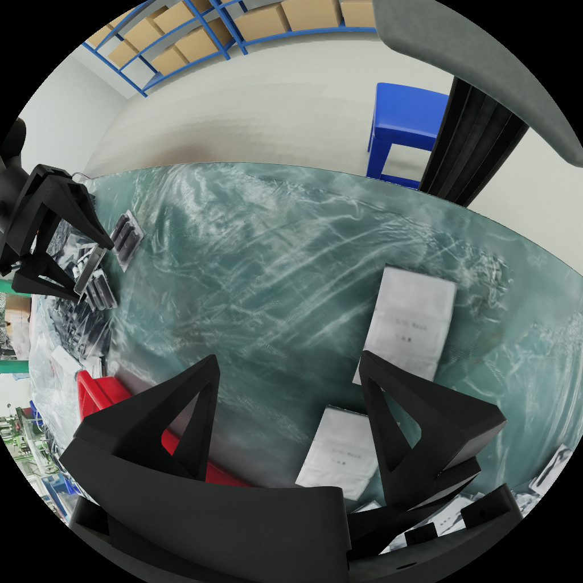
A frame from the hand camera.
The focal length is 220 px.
I need to move sideways to line up with the blister pack at (127, 239), and the move is 22.0 cm left.
The left/right displacement of point (53, 295) relative to the tool tip is 20.8 cm left.
For alignment with point (473, 119), the direction of travel is right.
Only counting the approach direction, the blister pack at (127, 239) is forward of the fingertip plane by 17.2 cm.
